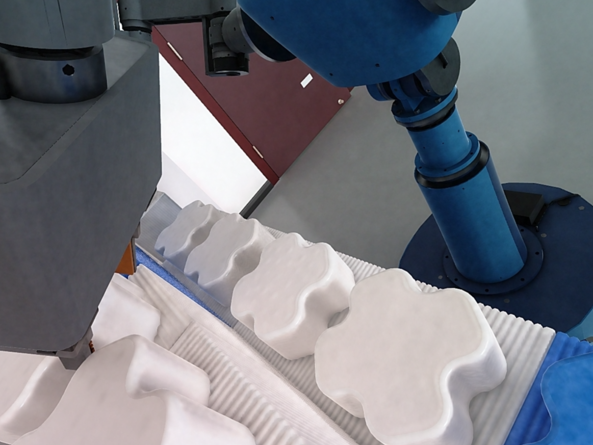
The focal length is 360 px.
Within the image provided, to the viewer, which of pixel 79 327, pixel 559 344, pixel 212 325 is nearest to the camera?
pixel 79 327

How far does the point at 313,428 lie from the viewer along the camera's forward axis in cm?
19.6

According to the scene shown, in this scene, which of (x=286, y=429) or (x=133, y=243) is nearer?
(x=286, y=429)

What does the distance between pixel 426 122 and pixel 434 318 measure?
20.18 inches

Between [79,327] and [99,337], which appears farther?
[99,337]

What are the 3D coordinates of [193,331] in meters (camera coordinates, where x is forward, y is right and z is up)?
(0.243, -0.071, -0.075)

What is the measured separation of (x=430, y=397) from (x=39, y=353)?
21.9 centimetres

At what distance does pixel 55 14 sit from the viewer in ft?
0.353

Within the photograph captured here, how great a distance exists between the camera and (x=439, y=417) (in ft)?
0.717

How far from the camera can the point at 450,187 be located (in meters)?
0.761

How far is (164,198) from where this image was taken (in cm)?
97.2

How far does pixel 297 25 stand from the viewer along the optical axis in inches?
21.11

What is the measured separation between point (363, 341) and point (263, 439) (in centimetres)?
13.6

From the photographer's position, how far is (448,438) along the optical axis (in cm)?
22.3

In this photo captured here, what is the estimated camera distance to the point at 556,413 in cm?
19.0

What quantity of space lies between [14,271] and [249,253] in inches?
14.43

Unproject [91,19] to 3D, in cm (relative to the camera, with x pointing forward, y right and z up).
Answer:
(11.6, -6.8, 6.7)

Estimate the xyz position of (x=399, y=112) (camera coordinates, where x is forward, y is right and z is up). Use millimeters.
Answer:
(703, 201, 216)

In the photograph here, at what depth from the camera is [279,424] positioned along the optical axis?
162mm

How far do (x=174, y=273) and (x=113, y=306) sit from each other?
0.404m

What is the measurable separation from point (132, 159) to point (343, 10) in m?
0.409

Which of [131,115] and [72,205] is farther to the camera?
[131,115]

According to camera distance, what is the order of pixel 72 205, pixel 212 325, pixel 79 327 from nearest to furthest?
pixel 72 205 < pixel 79 327 < pixel 212 325
